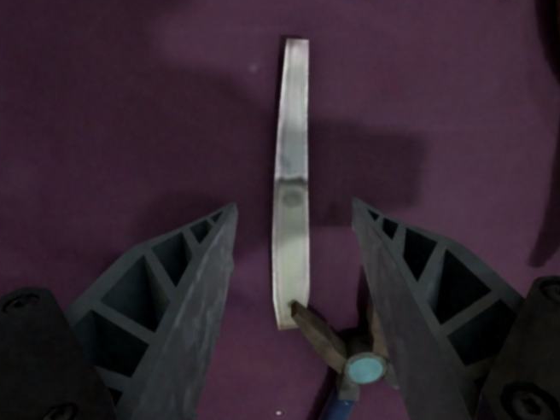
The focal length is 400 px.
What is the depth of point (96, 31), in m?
0.12
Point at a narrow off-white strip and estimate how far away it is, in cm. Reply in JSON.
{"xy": [293, 267], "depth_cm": 14.2}
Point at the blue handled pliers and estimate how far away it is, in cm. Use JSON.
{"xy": [362, 364], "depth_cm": 14.9}
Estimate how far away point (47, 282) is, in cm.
14.8
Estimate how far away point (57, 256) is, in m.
0.14
